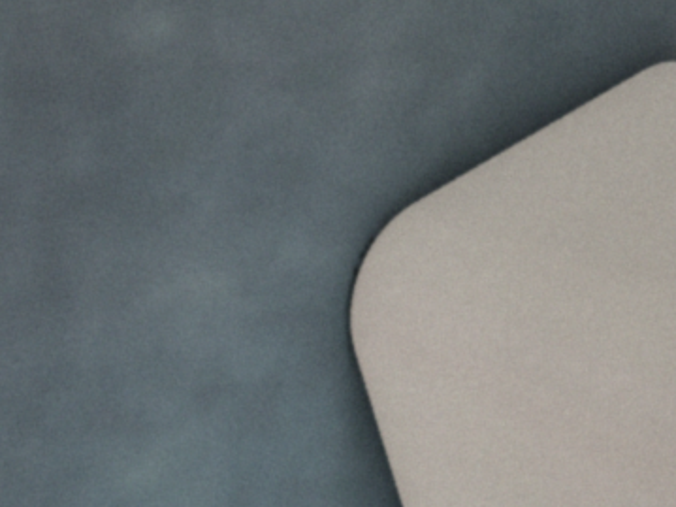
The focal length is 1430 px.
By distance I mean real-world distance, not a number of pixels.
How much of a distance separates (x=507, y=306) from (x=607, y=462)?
40 mm

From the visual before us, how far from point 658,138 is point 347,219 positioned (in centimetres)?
7.1

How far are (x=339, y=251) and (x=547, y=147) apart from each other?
5.5 cm

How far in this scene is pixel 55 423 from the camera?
292 mm

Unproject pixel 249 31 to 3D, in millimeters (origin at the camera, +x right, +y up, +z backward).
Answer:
(-18, 46, -298)

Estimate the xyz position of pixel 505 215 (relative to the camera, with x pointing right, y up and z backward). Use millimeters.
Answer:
(36, 8, -310)

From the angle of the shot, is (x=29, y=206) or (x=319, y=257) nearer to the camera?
(x=29, y=206)

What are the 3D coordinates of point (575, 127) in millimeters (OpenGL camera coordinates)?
(56, 30, -342)

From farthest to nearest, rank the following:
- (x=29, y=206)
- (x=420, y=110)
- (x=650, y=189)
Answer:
(x=420, y=110) > (x=650, y=189) > (x=29, y=206)

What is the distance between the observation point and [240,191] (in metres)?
0.30

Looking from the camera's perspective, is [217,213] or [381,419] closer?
[217,213]

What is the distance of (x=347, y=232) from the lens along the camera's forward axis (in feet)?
1.06

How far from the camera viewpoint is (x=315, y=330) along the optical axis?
325mm

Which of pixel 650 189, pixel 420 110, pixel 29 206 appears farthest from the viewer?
pixel 420 110

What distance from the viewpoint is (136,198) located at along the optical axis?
29.1 cm

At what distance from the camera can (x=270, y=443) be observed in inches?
12.79

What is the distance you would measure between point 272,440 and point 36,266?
2.91 inches

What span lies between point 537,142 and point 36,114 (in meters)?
0.12

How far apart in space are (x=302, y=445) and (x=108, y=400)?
53mm

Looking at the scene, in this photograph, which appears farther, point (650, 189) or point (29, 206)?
point (650, 189)

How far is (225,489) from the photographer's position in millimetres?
320

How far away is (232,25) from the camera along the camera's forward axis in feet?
0.97

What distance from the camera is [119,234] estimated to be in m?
0.29
